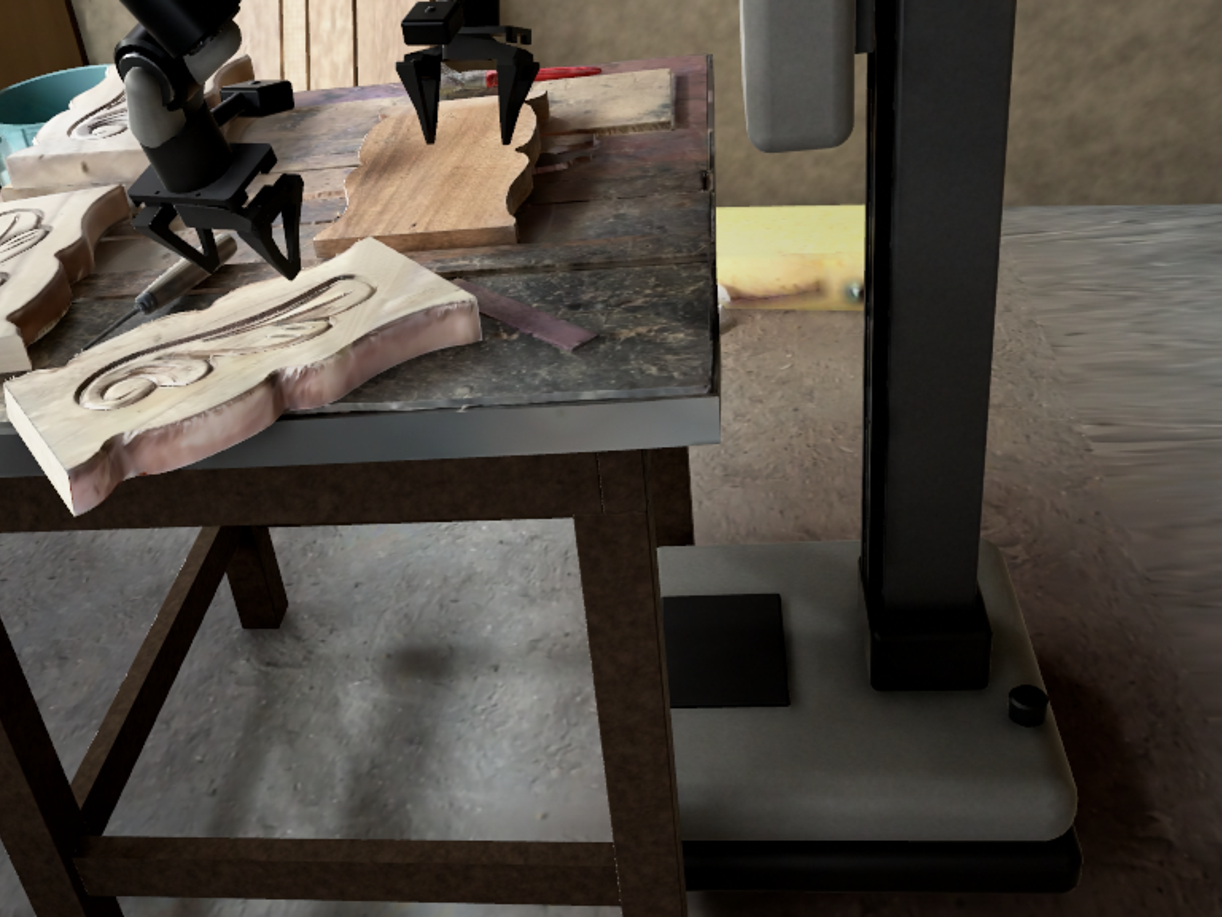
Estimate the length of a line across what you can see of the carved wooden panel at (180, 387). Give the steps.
True size ≈ 34.2 cm
Endpoints: (31, 452), (437, 275)
Size in pixels = √((437 − 31)² + (452 − 275)²) = 443 px
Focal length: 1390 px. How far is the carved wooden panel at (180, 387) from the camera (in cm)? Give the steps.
Depth = focal length × true size / size in pixels = 1390 × 34.2 / 443 = 107.3 cm
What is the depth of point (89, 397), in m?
1.043
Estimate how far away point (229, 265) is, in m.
1.288
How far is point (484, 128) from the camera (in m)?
1.422
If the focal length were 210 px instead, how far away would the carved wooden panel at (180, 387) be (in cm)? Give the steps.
Depth = focal length × true size / size in pixels = 210 × 34.2 / 443 = 16.2 cm
